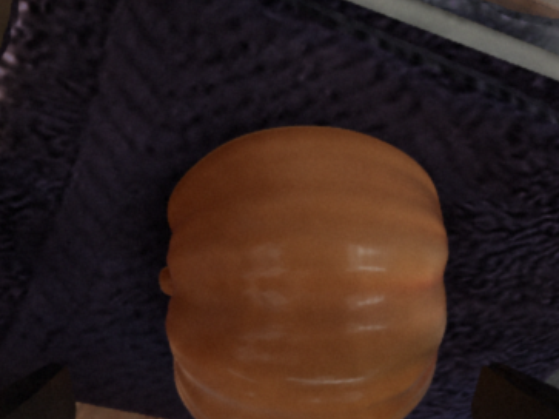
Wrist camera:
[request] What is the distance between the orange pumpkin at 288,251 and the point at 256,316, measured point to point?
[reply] 1.0 centimetres
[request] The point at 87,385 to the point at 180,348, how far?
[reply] 4.8 centimetres
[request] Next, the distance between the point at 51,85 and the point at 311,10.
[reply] 3.7 centimetres
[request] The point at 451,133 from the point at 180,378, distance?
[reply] 5.4 centimetres
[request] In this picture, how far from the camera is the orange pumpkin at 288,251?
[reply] 11.2 centimetres
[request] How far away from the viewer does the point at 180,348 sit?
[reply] 12.1 centimetres
